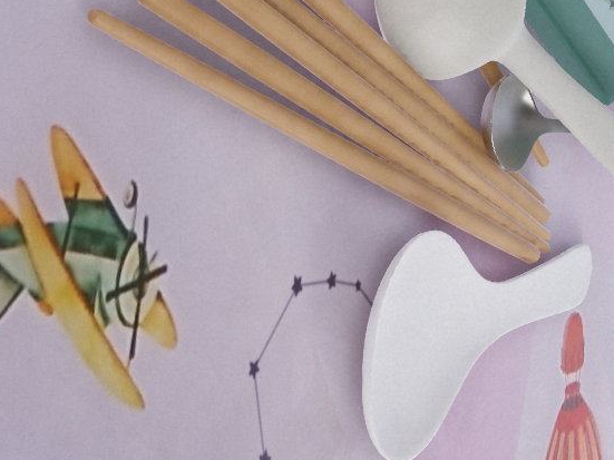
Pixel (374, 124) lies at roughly 45.9 centimeters from the camera.
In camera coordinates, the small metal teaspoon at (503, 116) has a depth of 53.3 centimeters.
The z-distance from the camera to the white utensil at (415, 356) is 49.5 centimeters.
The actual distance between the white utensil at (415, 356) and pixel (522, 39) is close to 10.1 centimeters.
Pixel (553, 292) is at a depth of 57.6 centimeters.
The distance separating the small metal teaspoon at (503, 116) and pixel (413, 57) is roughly 6.9 centimeters.
